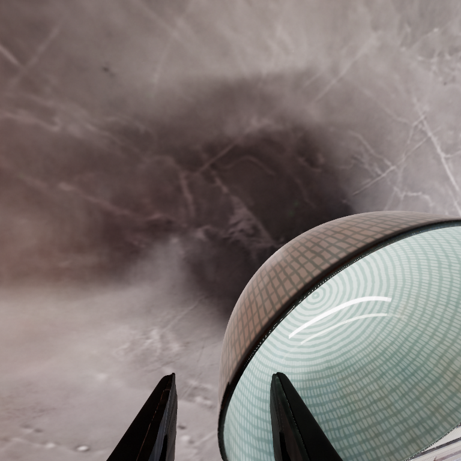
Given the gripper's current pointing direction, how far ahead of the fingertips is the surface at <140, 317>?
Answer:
38 mm
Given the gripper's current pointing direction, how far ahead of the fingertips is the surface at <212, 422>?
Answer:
47 mm
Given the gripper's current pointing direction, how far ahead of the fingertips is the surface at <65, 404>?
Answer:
30 mm
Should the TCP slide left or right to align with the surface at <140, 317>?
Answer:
Left
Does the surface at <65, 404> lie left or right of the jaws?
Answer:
Left
